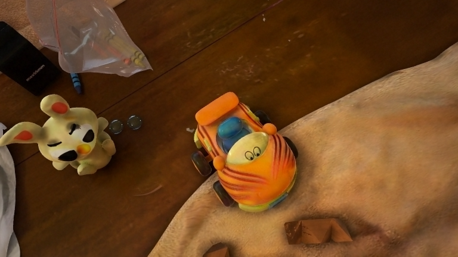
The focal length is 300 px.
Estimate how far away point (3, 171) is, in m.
0.361
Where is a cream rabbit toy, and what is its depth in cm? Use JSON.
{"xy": [67, 125], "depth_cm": 27.7}
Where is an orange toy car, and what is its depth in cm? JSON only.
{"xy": [250, 142], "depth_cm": 28.6}
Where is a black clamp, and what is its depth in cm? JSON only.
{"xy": [16, 49], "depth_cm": 34.7}
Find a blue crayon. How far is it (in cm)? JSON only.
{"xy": [78, 85], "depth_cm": 39.8}
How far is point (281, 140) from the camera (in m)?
0.298
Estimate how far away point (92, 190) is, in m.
0.351
